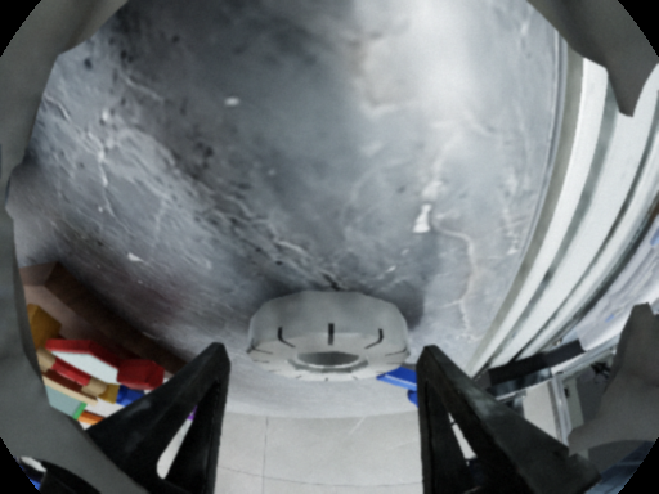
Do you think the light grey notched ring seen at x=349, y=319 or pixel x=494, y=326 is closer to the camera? The light grey notched ring seen at x=349, y=319, it seems.
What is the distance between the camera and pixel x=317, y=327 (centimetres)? Roughly 7.3 cm.
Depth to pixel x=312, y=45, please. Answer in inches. Roughly 1.3 in from the viewpoint.
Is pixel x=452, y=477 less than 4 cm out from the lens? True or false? False.
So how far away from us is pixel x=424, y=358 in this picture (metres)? Looks like 0.092 m.
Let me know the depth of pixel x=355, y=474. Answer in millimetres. Looks like 441 mm.
